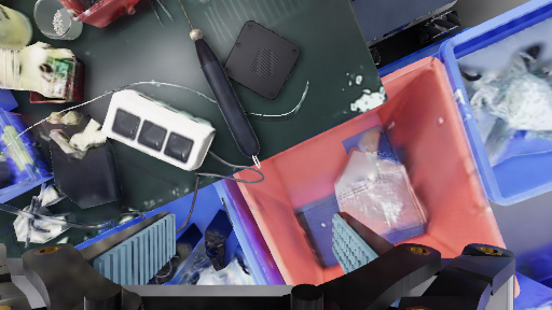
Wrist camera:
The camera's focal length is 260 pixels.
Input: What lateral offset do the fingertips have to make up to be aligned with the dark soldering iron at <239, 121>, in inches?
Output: 1.9 left
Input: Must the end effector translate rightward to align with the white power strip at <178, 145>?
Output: no
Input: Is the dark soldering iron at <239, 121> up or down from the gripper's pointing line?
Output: up
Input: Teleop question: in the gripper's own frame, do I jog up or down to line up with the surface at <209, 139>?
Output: up
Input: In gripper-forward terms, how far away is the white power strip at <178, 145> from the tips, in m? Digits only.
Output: 0.274
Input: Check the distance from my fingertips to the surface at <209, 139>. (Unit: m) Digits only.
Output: 0.316
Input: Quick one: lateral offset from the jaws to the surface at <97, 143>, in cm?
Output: 31.1 left
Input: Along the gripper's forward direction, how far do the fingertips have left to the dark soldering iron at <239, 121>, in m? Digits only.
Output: 0.276
